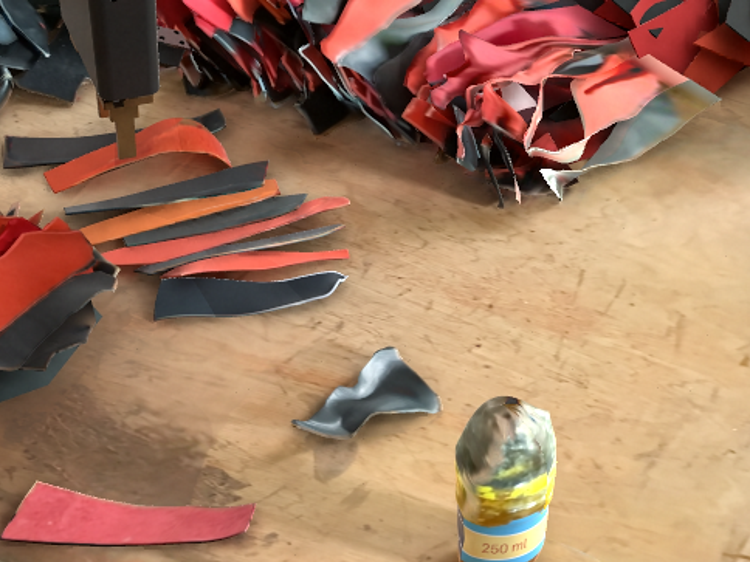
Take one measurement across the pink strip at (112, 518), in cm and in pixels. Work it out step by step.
True size ≈ 14.7 cm
Endpoints: (17, 510), (246, 531)
Size in pixels = √((246 - 17)² + (531 - 510)²) = 230 px
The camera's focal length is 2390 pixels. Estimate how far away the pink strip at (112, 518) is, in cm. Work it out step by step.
Depth = focal length · true size / size in pixels = 2390 · 14.7 / 230 = 152.8 cm
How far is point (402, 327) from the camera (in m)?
1.694
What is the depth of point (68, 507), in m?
1.524
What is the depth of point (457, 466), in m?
1.447
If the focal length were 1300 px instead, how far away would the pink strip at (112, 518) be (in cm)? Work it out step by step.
Depth = focal length · true size / size in pixels = 1300 · 14.7 / 230 = 83.1 cm
